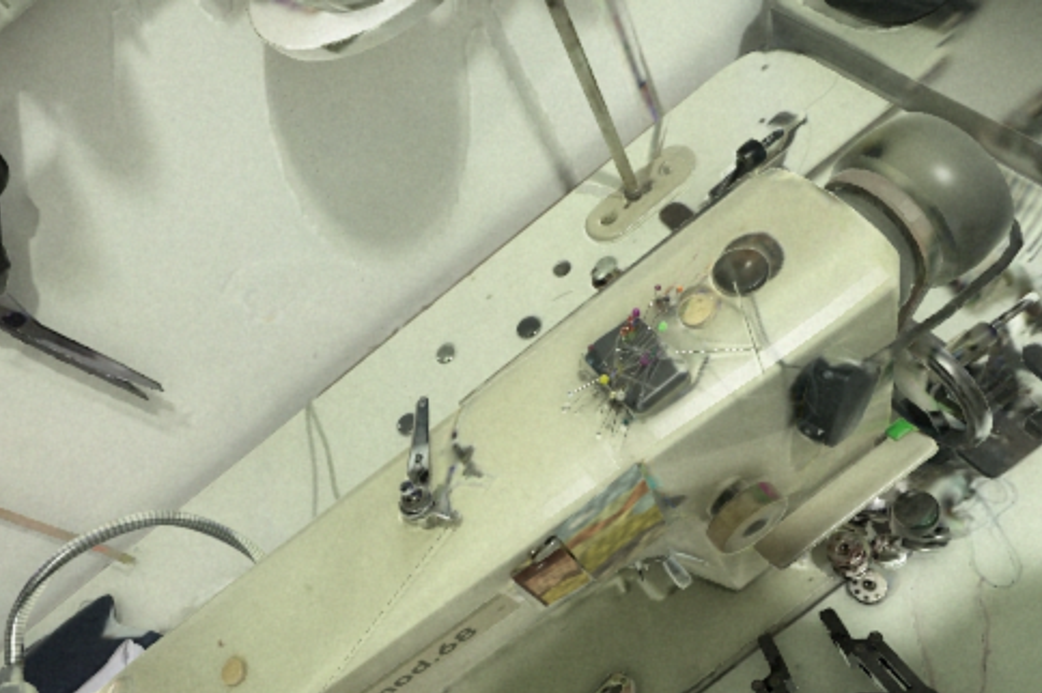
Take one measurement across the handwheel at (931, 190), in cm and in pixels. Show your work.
Physical size ≈ 8.0 cm
Edges: (875, 129), (989, 253)
Size in the image = sqrt((989 - 875)^2 + (253 - 129)^2) = 168 px
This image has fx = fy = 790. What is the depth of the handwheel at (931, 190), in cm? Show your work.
Depth = focal length * physical size / size in the image = 790 * 8.0 / 168 = 37.6 cm
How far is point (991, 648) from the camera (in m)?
0.44
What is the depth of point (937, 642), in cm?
45.6
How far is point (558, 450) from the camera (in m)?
0.35
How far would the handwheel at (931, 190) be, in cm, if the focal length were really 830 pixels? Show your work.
Depth = focal length * physical size / size in the image = 830 * 8.0 / 168 = 39.5 cm
